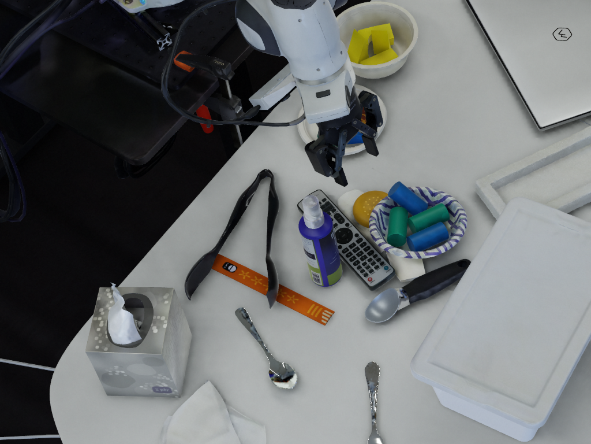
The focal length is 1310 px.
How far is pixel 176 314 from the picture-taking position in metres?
1.914

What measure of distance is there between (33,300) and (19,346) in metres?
0.121

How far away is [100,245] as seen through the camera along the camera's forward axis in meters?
3.070

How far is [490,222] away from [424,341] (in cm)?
32.5

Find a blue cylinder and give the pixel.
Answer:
(422,243)

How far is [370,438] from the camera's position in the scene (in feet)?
6.086

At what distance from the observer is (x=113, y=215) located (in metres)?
3.116

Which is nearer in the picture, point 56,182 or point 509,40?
point 509,40

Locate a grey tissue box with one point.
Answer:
[142, 359]

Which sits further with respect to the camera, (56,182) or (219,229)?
(56,182)

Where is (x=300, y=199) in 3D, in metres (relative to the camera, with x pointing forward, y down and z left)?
(2.127, -0.036, -0.008)

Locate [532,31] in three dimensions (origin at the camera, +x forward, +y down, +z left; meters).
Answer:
(2.240, -0.326, -0.407)

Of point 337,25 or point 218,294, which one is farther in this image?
point 218,294

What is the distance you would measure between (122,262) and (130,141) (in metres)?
1.014

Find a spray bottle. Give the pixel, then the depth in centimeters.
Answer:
(315,250), 193.8 centimeters

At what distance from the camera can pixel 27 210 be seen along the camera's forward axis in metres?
3.161

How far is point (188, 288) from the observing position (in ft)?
6.688

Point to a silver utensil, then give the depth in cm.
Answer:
[372,375], 192.0 cm

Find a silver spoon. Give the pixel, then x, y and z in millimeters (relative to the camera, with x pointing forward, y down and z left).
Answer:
[285,381], at (1927, 235, 15)

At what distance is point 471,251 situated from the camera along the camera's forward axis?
2.024 m

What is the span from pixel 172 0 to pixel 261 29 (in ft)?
1.167

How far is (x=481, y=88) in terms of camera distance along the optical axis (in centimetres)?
221.2
